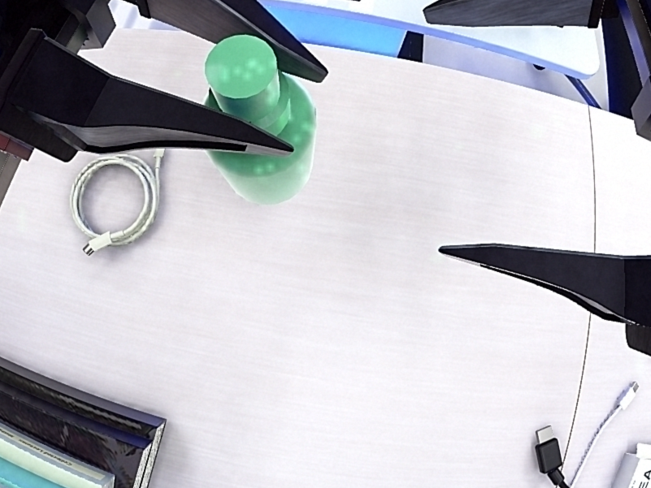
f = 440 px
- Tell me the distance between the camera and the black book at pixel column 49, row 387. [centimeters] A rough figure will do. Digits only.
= 27
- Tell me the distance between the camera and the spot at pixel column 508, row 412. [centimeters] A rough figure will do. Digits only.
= 32
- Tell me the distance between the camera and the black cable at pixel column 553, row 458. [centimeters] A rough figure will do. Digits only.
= 30
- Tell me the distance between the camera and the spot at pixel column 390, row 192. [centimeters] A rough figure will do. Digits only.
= 33
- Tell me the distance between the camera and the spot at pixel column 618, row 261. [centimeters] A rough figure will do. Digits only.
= 10
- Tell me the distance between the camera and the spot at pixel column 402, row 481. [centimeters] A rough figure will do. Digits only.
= 30
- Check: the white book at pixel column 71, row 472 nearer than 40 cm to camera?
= Yes.
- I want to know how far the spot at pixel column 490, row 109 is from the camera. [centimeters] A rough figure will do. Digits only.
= 35
